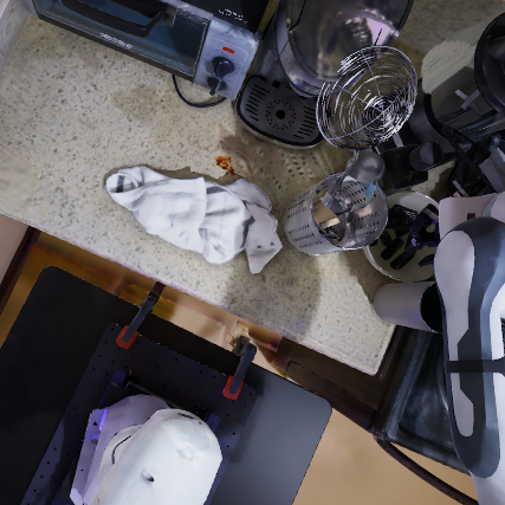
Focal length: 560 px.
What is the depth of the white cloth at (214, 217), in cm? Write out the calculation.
Physical size ≈ 29.6 cm
Opposite edges: (110, 194), (276, 232)
Size in the image = √((276 − 110)² + (232 − 194)²) = 170 px
Depth = focal length × physical size ÷ size in the image = 560 × 29.6 ÷ 170 = 97.5 cm
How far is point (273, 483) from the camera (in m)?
1.021
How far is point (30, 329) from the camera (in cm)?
100.7
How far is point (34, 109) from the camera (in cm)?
98.8
